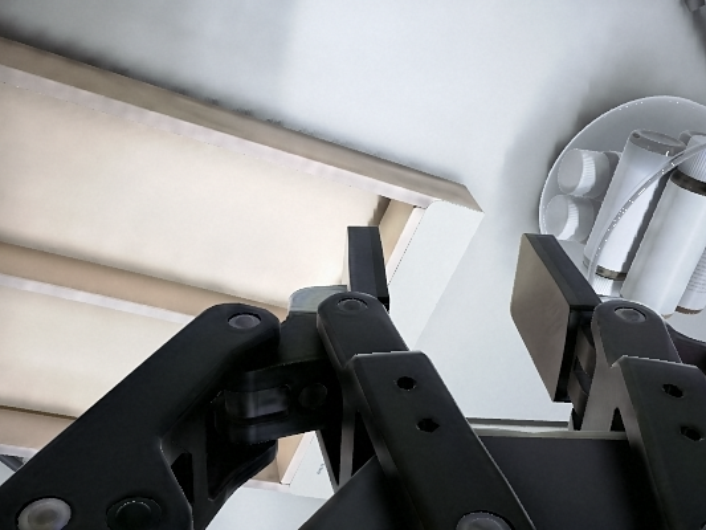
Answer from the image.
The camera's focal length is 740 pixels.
From the viewpoint of this photo, the clear container seen at (579, 194) is 32.4 cm away.
distance from point (260, 402) to the clear container seen at (579, 194) is roughly 23.7 cm
The photo places the white bottle seen at (660, 289) at a depth of 31.8 cm.
